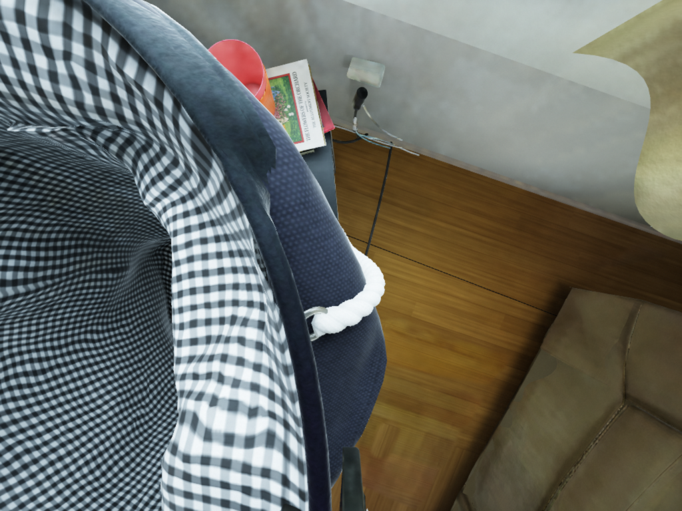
What depth would a depth sensor at the camera report for point (79, 48) in inches? Leave out the unit.
Answer:
3.7
how far away is point (116, 86) from the camera in this shot
(in inches) Leave out the unit.
Answer:
3.9
Length of the straight line joining point (234, 196) and point (152, 263) in inches? Leave out the unit.
Answer:
18.7
How far does the camera sit from point (302, 291) in inches? Leave out the unit.
Answer:
4.4
From the camera's point of view, which is nearer: point (234, 196) or point (31, 374)?
Answer:
point (234, 196)
What depth would a depth sensor at the camera report for point (152, 263) in inches? Leave out the unit.
Answer:
18.6
Judging from the image, how far is point (31, 374) from point (116, 86) in inches? Leave out the unit.
Answer:
13.8
